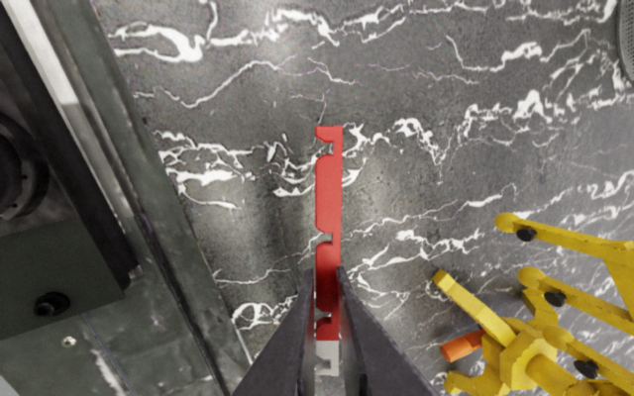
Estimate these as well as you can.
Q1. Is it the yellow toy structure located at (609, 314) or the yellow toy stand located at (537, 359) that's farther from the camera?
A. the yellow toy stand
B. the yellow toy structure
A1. A.

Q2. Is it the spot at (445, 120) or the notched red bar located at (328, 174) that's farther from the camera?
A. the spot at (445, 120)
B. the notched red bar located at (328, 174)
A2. A.

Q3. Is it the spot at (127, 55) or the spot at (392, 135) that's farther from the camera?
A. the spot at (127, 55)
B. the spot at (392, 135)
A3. B.

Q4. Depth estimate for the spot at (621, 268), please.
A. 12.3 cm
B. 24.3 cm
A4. A.

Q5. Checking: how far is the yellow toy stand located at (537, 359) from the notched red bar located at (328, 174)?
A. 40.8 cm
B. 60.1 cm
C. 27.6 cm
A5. C.

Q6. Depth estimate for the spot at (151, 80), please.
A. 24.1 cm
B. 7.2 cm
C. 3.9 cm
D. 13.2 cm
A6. D.

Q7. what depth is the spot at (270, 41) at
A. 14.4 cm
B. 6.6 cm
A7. A.

